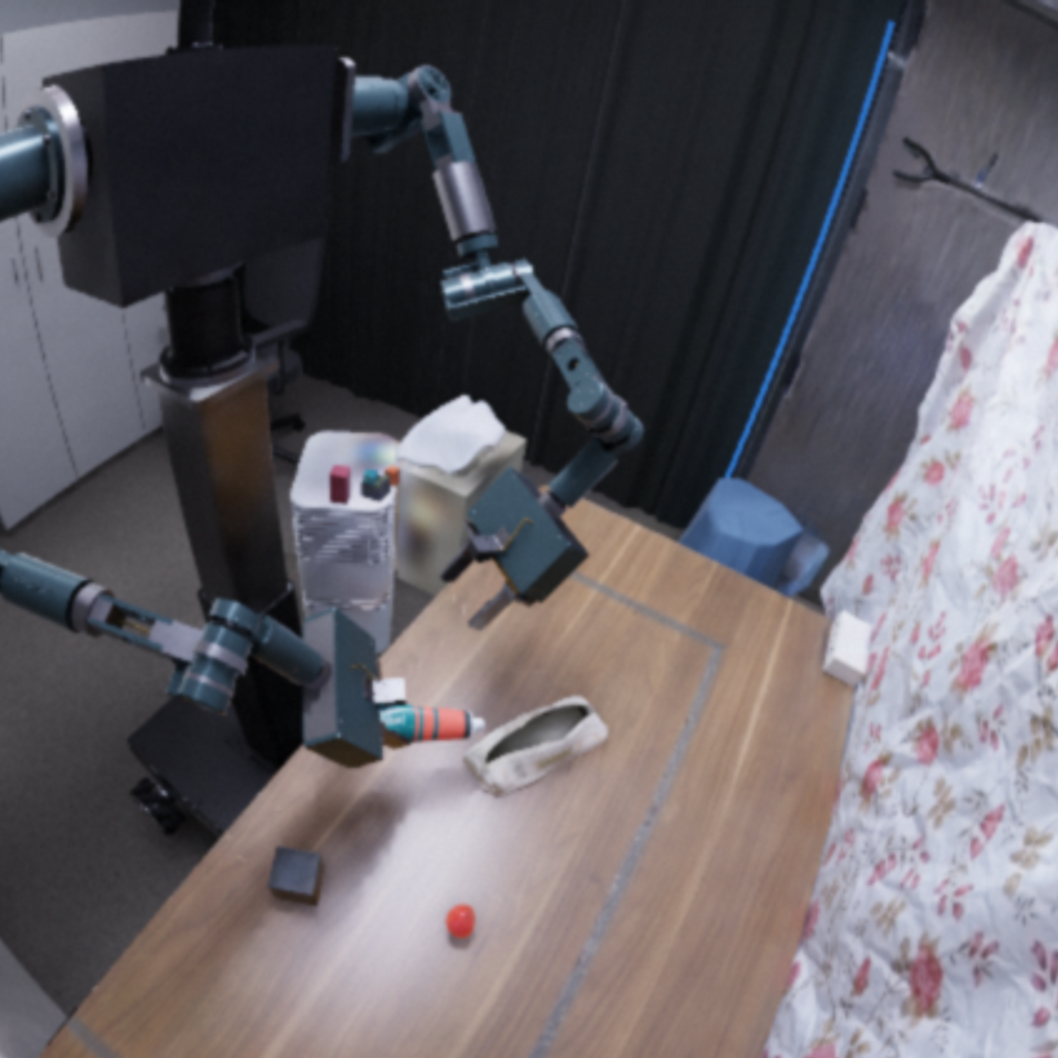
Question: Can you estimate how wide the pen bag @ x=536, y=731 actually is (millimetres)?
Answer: I'd say 85 mm.

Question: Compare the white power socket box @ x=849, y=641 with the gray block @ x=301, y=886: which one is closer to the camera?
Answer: The nearer one is the gray block.

